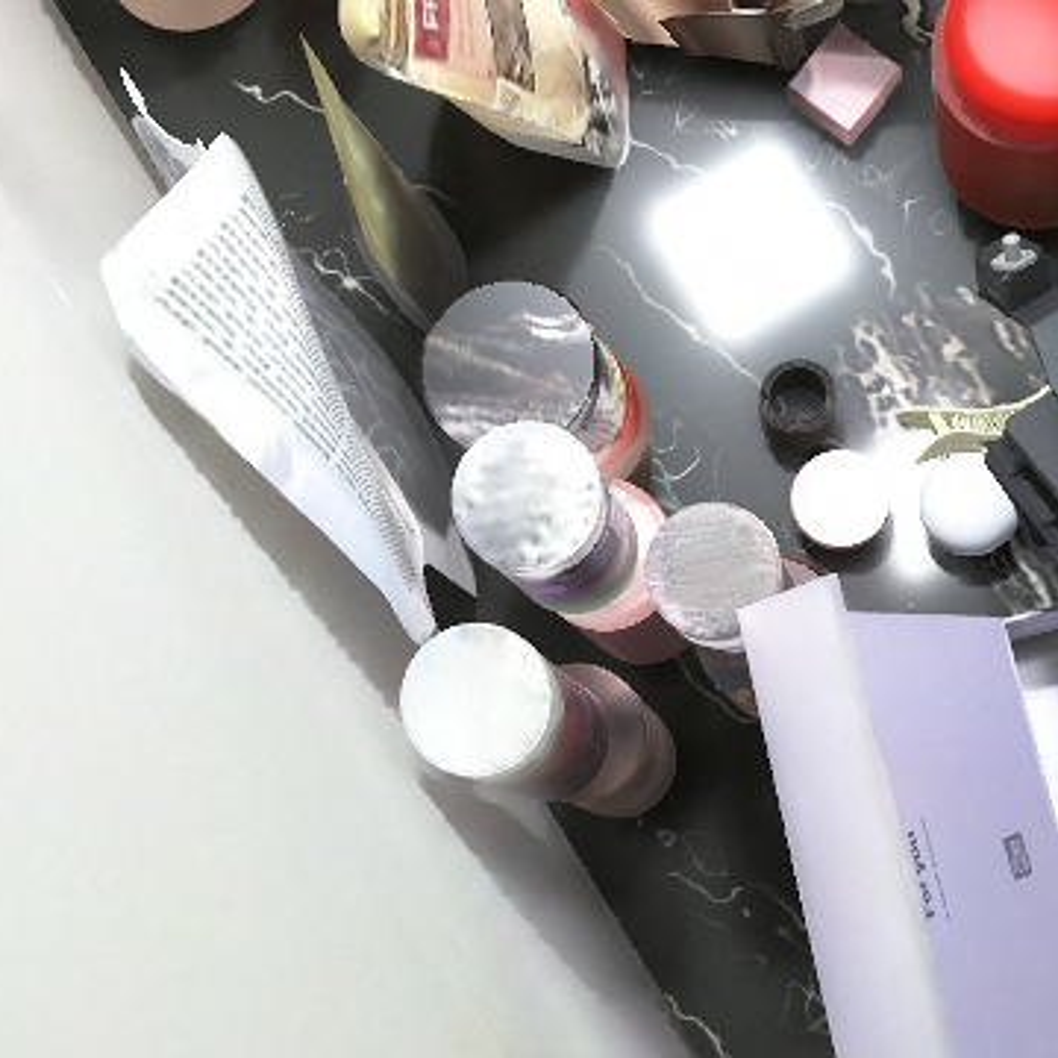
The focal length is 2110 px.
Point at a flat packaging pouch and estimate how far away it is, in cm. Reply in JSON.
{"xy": [198, 254], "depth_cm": 80.8}
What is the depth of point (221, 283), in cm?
81.1
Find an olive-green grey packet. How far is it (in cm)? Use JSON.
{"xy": [412, 274], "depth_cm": 106.9}
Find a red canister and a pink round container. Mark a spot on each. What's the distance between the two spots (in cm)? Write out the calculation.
Red canister: at (1024, 186), depth ≈ 105.3 cm
Pink round container: at (827, 506), depth ≈ 108.6 cm
Gap in the image plane ≈ 18.4 cm
Depth gap = 108.6 − 105.3 = 3.3 cm
Straight-line distance = √(gap in the image plane² + depth gap²) = √(18.4² + 3.3²) = 18.7 cm
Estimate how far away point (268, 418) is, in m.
0.796
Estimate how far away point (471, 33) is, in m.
0.995
